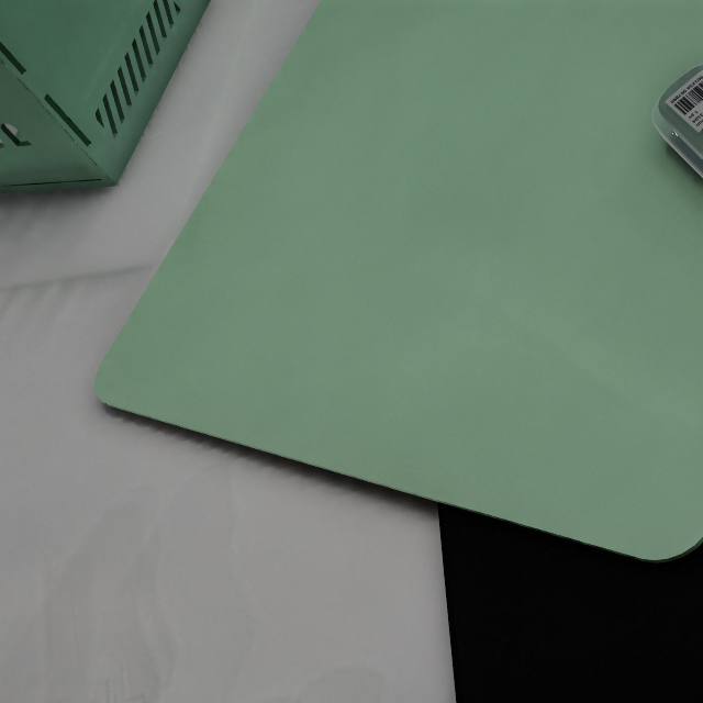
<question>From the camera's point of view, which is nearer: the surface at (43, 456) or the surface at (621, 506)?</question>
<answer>surface at (621, 506)</answer>
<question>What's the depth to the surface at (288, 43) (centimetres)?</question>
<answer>57.7</answer>
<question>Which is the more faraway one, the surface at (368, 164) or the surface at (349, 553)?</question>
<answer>surface at (368, 164)</answer>
